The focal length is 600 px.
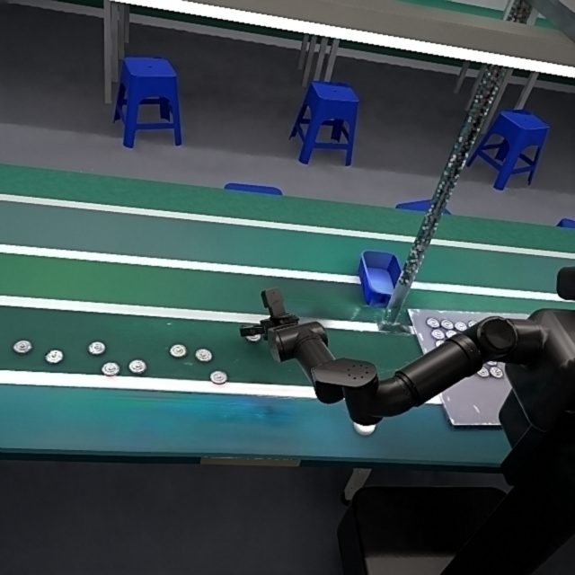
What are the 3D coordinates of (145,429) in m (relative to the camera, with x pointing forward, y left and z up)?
(1.488, 0.351, -0.351)

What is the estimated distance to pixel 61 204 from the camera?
2074mm

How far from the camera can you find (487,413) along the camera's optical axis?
5.632 ft

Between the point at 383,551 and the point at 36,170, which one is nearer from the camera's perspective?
the point at 383,551

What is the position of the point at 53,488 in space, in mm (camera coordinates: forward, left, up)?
(2105, 821, -705)

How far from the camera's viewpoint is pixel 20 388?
1.506m

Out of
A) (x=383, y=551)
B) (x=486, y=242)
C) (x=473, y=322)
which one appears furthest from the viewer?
(x=486, y=242)

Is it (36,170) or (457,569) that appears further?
(36,170)

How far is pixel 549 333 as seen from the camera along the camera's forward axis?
1.274 meters

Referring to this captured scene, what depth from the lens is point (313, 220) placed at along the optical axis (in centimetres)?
229.8

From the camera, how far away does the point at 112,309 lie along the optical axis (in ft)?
5.763

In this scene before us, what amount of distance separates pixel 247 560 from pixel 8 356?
42.14 inches

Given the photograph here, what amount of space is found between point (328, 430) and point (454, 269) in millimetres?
931

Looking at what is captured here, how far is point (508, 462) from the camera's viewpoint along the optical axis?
4.703 ft

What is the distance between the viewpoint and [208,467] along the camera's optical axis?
7.472ft

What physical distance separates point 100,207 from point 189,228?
0.318 m

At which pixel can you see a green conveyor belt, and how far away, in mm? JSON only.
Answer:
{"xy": [84, 328], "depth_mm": 1685}

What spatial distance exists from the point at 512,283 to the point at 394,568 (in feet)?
3.585
